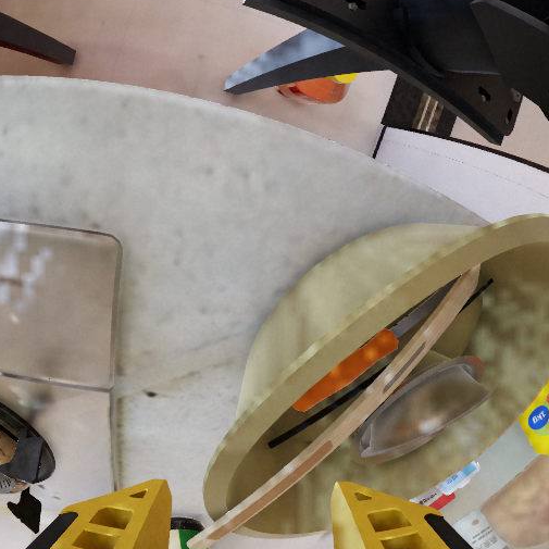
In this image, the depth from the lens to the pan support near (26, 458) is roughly 17 centimeters.
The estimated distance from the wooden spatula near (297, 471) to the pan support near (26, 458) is 21 centimeters.
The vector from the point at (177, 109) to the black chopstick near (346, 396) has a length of 25 centimeters.
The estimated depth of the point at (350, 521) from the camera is 7 centimeters.
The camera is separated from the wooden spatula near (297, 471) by 18 centimeters.
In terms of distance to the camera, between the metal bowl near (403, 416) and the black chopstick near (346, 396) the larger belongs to the black chopstick.
